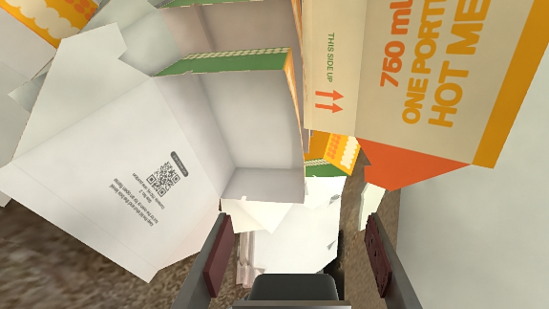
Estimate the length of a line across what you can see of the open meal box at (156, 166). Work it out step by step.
Real span ≈ 20.7 cm
Opposite edges: (106, 257), (221, 51)
Span in the image = sqrt((221 - 106)^2 + (257 - 51)^2) = 236 px
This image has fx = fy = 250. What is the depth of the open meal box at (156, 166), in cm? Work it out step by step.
Depth = focal length * real span / span in the image = 250 * 20.7 / 236 = 21.9 cm
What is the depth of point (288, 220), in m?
0.54
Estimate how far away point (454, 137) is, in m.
0.20
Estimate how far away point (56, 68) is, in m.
0.14
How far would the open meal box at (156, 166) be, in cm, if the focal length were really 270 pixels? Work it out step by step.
Depth = focal length * real span / span in the image = 270 * 20.7 / 236 = 23.7 cm
